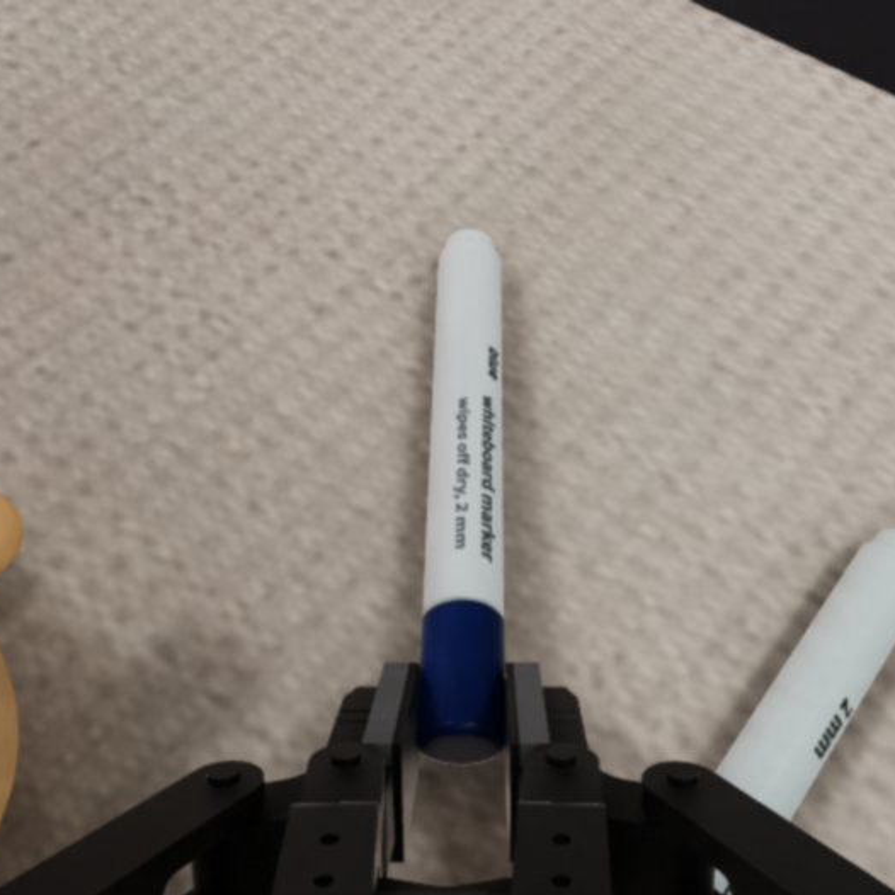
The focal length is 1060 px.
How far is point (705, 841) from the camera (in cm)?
14.9
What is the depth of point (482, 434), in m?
0.241
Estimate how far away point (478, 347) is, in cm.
25.6
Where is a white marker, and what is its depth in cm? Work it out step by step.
Pixel: (870, 608)
Edges: (798, 643), (868, 688)
Apparent size = sqrt((868 - 798)^2 + (688 - 643)^2) = 83 px
Actual size: about 1.7 cm
Depth = focal length * actual size / apparent size = 1060 * 1.7 / 83 = 21.7 cm
